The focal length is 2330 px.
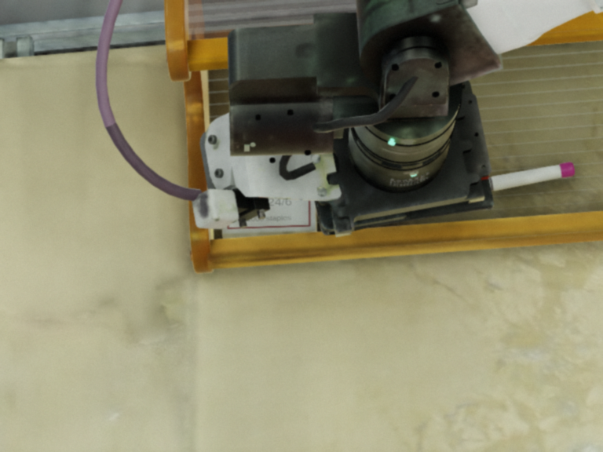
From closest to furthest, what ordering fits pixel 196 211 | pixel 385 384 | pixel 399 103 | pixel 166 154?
pixel 399 103 < pixel 196 211 < pixel 385 384 < pixel 166 154

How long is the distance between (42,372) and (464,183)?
289mm

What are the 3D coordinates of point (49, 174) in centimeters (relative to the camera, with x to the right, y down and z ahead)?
(-16.2, -3.3, 150.4)

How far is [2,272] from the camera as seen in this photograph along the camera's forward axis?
1.461m

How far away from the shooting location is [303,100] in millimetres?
1218

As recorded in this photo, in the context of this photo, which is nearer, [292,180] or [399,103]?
[399,103]

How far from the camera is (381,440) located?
1.373 meters

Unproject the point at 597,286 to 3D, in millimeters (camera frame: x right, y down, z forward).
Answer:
(181, 37, 1427)

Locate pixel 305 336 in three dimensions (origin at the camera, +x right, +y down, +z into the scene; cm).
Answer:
(0.2, 6.7, 141.9)

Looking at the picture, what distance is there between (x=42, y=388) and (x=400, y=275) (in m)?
0.230

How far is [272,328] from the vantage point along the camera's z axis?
1.424 m

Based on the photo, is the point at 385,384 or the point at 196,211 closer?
the point at 196,211

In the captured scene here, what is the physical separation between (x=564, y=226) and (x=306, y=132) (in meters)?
0.254

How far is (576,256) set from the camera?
1441 millimetres

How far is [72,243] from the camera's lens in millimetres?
1470

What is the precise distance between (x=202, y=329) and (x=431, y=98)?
310 mm

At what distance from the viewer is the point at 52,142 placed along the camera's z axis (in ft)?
4.983

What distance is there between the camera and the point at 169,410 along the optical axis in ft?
4.573

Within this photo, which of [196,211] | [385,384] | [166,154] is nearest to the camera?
[196,211]

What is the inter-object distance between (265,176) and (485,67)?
0.182 meters

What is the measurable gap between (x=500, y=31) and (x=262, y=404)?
0.333 meters

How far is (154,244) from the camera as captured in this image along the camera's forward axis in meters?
1.466

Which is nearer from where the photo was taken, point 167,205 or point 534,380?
point 534,380
